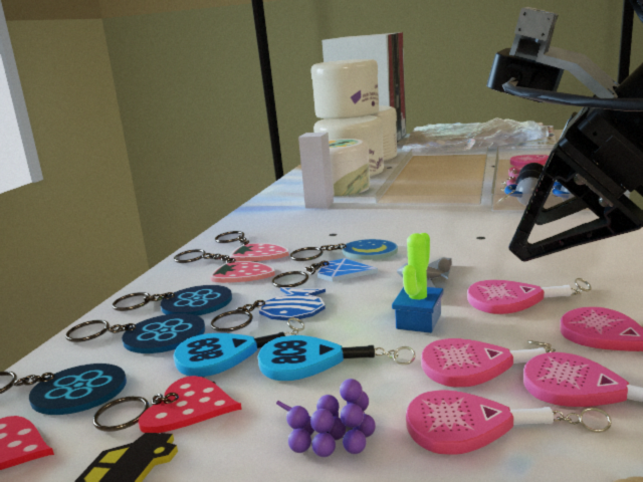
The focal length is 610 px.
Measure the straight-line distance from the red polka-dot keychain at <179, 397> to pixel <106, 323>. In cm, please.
Around 12.4 cm
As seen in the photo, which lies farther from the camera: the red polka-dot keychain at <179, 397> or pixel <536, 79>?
Pixel <536, 79>
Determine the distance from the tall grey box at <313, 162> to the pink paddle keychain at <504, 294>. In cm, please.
Around 30.3 cm
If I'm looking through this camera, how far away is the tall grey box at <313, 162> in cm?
Around 66.2 cm
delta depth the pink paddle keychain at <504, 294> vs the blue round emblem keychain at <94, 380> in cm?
Around 5.7 cm
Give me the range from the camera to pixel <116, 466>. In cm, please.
Around 28.5 cm
